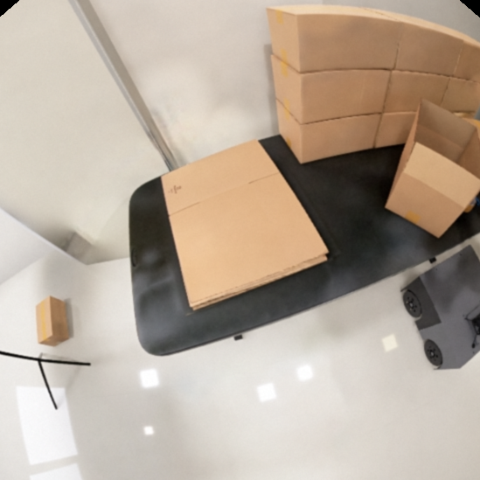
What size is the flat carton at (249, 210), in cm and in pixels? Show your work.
Actual size ≈ 44.0 cm
Endpoints: (174, 240), (294, 194)
Apparent size = √((294 − 174)² + (240 − 194)²) = 129 px
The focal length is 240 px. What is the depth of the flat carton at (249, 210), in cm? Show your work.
Depth = focal length × actual size ÷ apparent size = 240 × 44.0 ÷ 129 = 81.9 cm
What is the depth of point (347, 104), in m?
0.637
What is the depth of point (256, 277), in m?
0.702
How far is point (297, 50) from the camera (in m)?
0.455
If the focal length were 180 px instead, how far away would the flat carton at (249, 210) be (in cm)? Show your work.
Depth = focal length × actual size ÷ apparent size = 180 × 44.0 ÷ 129 = 61.4 cm
